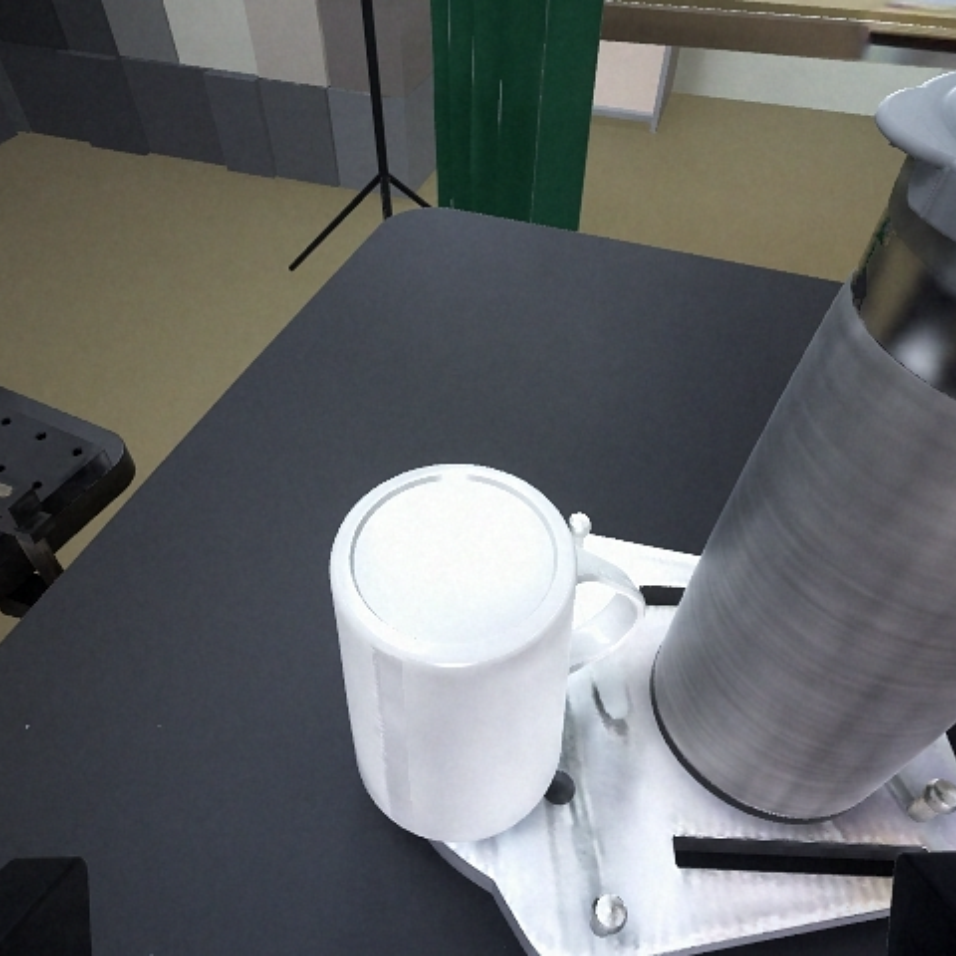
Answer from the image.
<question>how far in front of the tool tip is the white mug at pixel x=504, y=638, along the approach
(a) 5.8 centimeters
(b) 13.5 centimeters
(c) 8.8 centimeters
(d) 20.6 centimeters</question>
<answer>c</answer>
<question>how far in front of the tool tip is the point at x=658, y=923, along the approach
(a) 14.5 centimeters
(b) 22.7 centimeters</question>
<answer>a</answer>
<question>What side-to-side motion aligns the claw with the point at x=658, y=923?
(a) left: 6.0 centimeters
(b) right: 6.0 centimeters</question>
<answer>b</answer>
